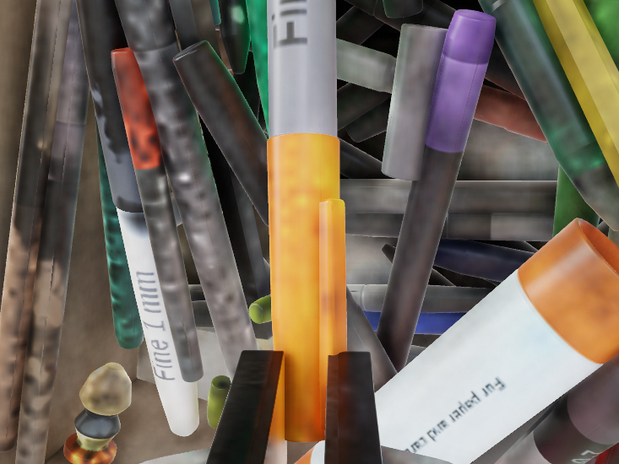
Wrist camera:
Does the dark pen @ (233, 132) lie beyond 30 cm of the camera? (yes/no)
No.
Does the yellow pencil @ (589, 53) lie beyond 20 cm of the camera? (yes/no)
No.
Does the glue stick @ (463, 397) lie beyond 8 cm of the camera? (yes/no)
Yes.
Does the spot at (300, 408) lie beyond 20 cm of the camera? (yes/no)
No.
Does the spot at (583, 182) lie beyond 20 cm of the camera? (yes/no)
No.
